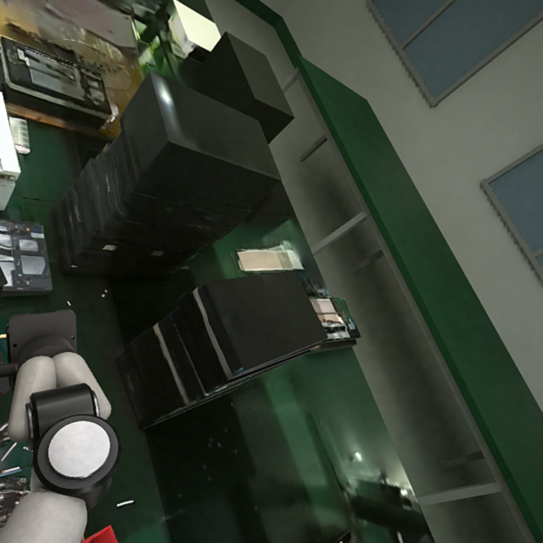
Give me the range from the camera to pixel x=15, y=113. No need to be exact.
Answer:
99cm
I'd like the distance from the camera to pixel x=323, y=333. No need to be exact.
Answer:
82cm
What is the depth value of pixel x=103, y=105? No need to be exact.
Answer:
111cm
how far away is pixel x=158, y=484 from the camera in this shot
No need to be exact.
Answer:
80cm
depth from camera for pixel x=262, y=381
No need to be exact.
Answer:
111cm
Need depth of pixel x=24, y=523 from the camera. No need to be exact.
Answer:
29cm
